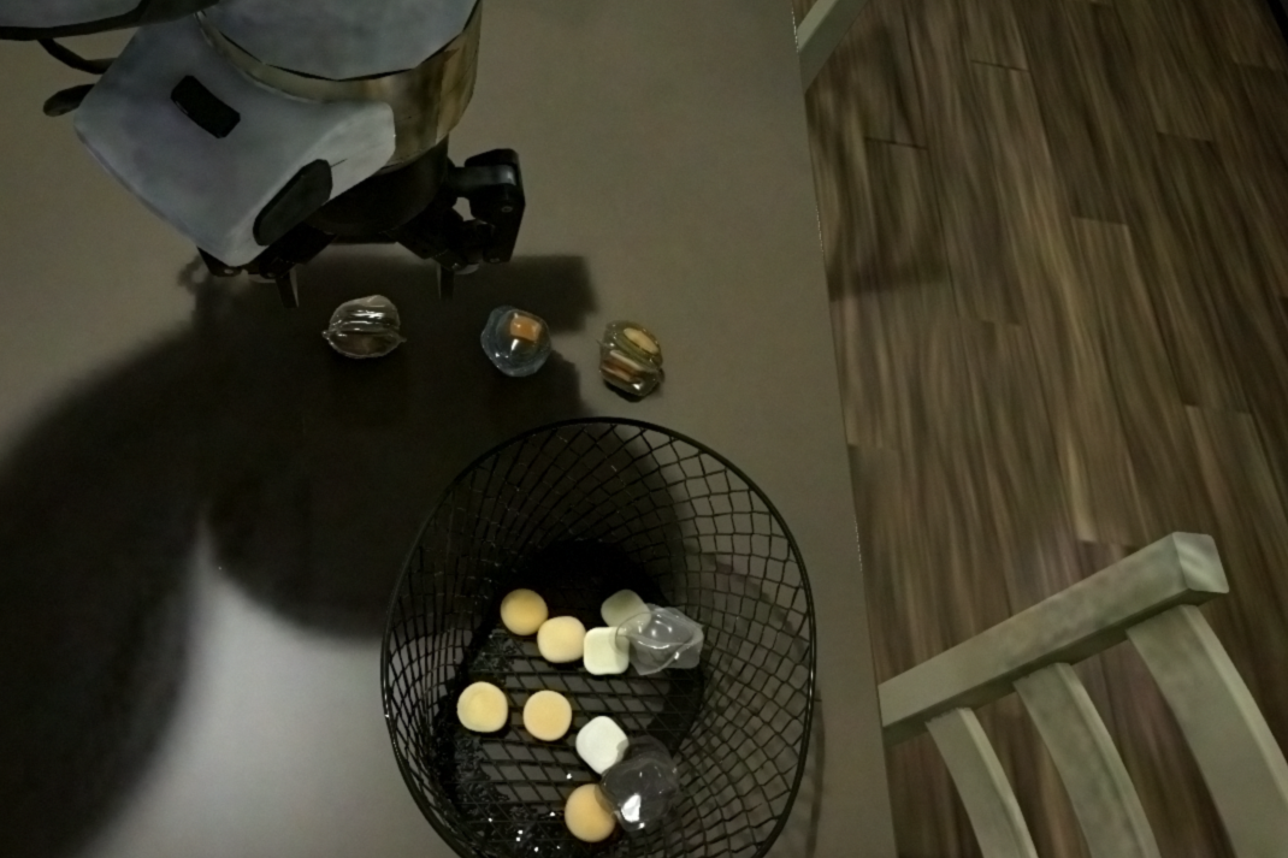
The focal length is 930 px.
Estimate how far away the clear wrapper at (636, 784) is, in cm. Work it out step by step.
Actual span ≈ 4.1 cm
Endpoints: (608, 813), (669, 752)
Span in the image = sqrt((669 - 608)^2 + (813 - 752)^2) = 86 px
Depth = focal length * actual span / span in the image = 930 * 4.1 / 86 = 44.3 cm
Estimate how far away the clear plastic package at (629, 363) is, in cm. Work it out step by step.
Actual span ≈ 4.2 cm
Endpoints: (629, 320), (629, 391)
Span in the image = 391 - 320 = 71 px
Depth = focal length * actual span / span in the image = 930 * 4.2 / 71 = 55.0 cm
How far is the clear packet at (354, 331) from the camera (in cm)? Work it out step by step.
Actual span ≈ 4.0 cm
Endpoints: (328, 340), (398, 317)
Span in the image = sqrt((398 - 328)^2 + (340 - 317)^2) = 74 px
Depth = focal length * actual span / span in the image = 930 * 4.0 / 74 = 50.3 cm
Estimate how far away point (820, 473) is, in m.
0.546
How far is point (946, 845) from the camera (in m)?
1.360
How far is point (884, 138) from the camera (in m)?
2.041
